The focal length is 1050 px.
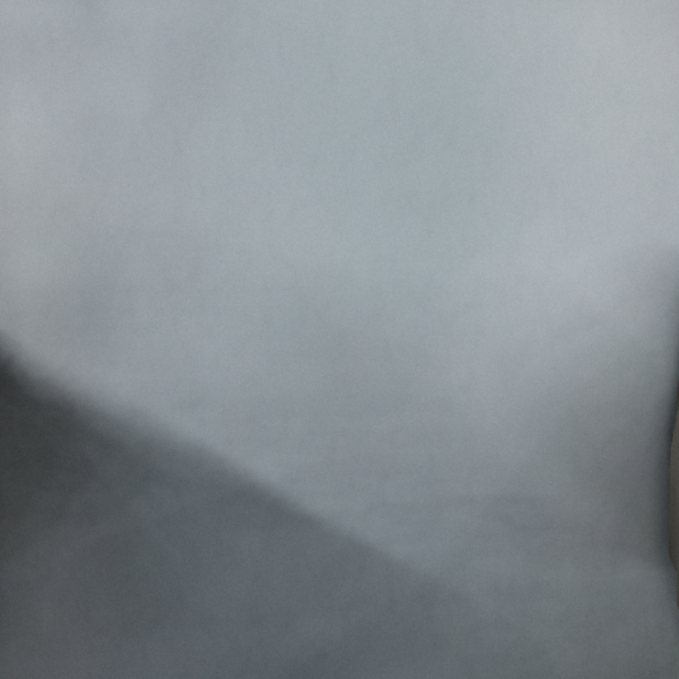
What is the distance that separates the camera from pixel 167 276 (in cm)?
9.4

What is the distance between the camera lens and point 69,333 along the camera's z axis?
0.095 metres

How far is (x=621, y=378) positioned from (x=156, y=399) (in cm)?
4.3

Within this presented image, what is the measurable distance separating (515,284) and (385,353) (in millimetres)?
13

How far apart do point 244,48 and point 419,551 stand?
0.050 metres

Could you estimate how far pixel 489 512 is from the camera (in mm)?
101

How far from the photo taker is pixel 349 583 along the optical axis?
10.3 centimetres

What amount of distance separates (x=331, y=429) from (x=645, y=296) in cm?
3.1

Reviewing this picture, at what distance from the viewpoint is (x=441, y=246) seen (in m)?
0.093

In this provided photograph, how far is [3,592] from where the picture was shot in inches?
4.03

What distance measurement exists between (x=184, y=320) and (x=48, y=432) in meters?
0.017

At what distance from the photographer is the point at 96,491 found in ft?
0.326

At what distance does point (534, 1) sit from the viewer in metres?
0.088

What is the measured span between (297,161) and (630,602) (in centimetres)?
5.4

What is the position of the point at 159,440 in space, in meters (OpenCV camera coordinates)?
(-0.017, 0.009, 0.098)

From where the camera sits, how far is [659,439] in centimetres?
9.9

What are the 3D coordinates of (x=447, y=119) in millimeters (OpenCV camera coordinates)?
(9, -19, 90)

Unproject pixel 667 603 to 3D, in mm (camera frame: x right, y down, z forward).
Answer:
(32, 26, 104)
